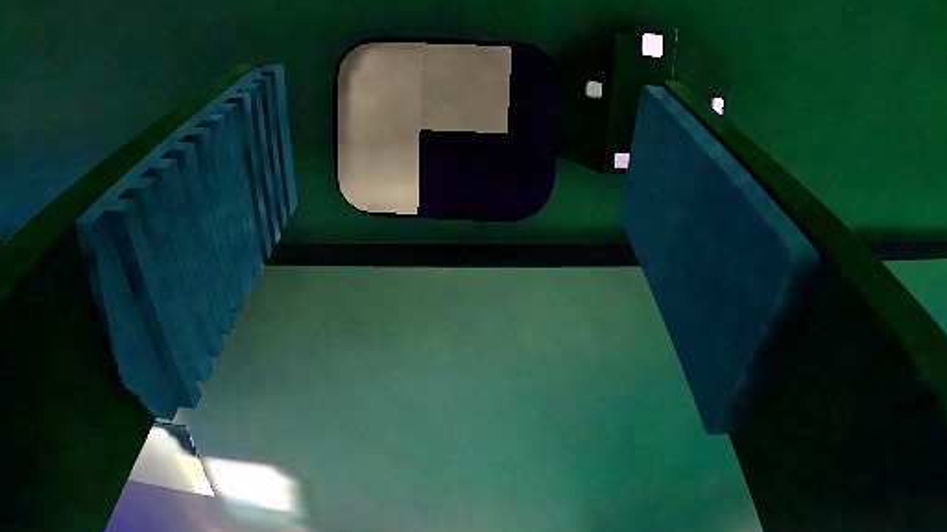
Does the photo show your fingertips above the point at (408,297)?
yes
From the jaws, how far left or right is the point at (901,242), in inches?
4.7 right
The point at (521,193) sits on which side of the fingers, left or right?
right
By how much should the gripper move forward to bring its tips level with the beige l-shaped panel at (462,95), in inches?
0.9
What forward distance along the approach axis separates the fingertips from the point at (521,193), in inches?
0.7
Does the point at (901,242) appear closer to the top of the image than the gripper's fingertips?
no
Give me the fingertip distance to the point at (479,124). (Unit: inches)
0.9
